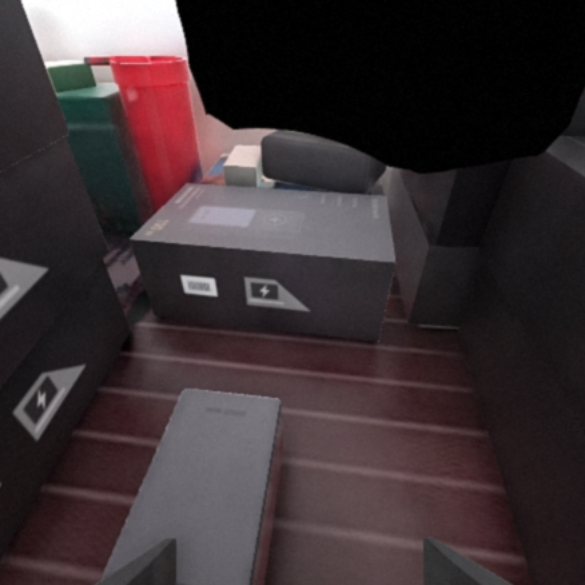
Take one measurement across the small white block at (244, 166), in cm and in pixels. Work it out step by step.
Real span ~ 3.5 cm
Edges: (223, 166), (261, 166)
Span in pixels = 261 - 223 = 38 px
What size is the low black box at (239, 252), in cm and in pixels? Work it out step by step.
Real span ~ 18.2 cm
Edges: (129, 239), (393, 270)
Span in pixels = sqrt((393 - 129)**2 + (270 - 239)**2) = 266 px
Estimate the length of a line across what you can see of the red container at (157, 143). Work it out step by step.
Real span ~ 6.2 cm
Edges: (134, 150), (196, 134)
Span in pixels = sqrt((196 - 134)**2 + (150 - 134)**2) = 64 px
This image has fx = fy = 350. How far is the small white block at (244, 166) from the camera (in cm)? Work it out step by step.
Depth = focal length * real span / span in pixels = 350 * 3.5 / 38 = 32.2 cm
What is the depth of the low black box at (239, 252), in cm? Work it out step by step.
Depth = focal length * real span / span in pixels = 350 * 18.2 / 266 = 23.9 cm
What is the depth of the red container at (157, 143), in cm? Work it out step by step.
Depth = focal length * real span / span in pixels = 350 * 6.2 / 64 = 33.9 cm
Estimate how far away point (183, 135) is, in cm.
33.8
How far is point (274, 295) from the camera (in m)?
0.25
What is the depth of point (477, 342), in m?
0.23
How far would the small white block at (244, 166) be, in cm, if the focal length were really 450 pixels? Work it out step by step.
Depth = focal length * real span / span in pixels = 450 * 3.5 / 38 = 41.4 cm
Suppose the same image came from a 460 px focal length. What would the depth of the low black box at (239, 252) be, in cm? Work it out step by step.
Depth = focal length * real span / span in pixels = 460 * 18.2 / 266 = 31.5 cm
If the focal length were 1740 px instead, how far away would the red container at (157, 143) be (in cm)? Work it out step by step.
Depth = focal length * real span / span in pixels = 1740 * 6.2 / 64 = 168.6 cm
